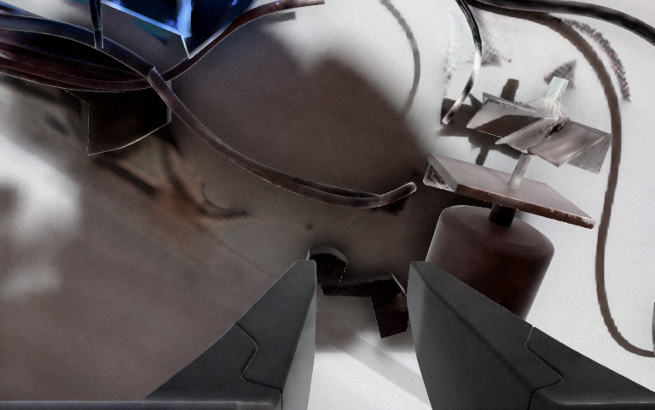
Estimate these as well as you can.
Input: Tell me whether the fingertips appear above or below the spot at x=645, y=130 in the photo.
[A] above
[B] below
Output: B
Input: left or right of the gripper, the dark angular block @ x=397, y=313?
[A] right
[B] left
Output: A
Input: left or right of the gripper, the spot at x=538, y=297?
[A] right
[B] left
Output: A
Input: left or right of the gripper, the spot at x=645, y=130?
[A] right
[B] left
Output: A
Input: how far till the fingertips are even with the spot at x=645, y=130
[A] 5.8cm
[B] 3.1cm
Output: A
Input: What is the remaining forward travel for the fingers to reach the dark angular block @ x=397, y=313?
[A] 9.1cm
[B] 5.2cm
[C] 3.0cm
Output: B
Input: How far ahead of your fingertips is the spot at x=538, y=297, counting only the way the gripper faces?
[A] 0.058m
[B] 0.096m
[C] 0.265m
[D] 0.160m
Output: A
